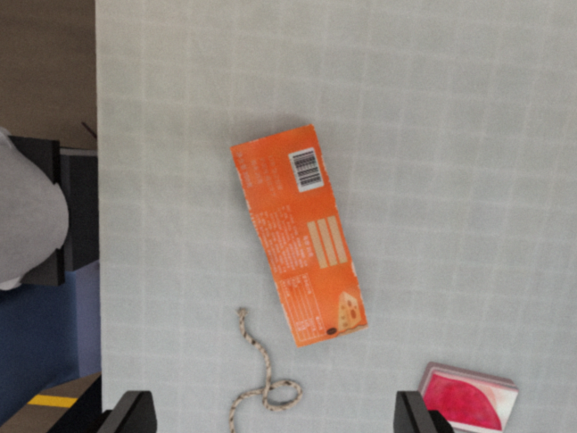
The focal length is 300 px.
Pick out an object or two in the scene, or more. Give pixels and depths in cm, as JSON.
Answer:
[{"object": "orange cardboard box", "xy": [309, 297], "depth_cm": 31.6}]

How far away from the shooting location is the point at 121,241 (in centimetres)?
36.9

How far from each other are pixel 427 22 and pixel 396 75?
6.2 cm

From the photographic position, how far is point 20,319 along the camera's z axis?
458 millimetres

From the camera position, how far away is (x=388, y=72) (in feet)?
1.050

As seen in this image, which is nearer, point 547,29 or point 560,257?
point 547,29

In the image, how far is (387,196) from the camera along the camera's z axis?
34.5cm

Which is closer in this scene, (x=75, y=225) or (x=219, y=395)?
(x=75, y=225)

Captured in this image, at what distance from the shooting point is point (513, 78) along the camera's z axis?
1.031ft

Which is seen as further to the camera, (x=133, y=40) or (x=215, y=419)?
(x=215, y=419)

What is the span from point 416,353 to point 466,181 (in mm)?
229

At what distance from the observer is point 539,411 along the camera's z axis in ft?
1.273

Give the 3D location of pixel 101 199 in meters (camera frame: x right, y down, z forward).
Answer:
(-0.216, -0.020, 0.361)

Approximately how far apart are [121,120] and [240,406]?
38.6cm

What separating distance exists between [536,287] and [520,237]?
0.072m

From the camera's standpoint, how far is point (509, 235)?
346 millimetres

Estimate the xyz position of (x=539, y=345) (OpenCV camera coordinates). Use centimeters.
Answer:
(33.3, 17.0, 37.0)

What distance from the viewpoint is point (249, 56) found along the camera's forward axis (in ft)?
1.064
